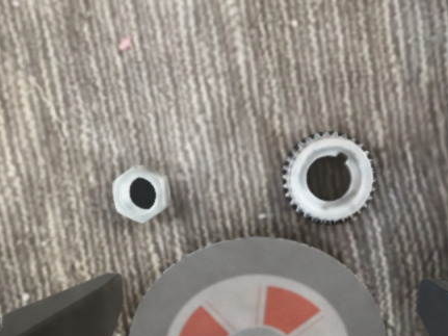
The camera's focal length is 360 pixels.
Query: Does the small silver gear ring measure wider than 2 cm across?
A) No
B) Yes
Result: B
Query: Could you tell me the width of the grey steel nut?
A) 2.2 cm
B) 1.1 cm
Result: A
